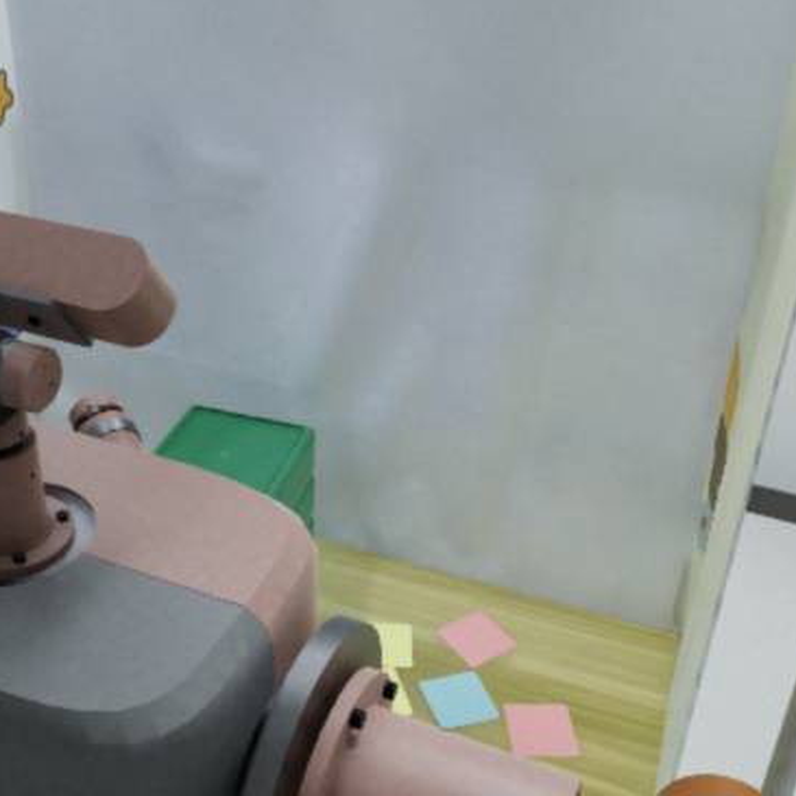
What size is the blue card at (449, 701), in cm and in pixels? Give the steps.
Physical size ≈ 7.6 cm
Endpoints: (429, 706), (488, 694)
Apparent size = √((488 − 429)² + (706 − 694)²) = 60 px
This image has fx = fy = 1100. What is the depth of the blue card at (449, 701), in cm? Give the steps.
Depth = focal length × physical size / apparent size = 1100 × 7.6 / 60 = 139.3 cm
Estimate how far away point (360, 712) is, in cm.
55.4
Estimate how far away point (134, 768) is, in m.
0.501
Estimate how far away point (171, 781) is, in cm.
51.3
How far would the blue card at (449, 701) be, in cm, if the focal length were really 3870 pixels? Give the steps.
Depth = focal length × physical size / apparent size = 3870 × 7.6 / 60 = 490.2 cm
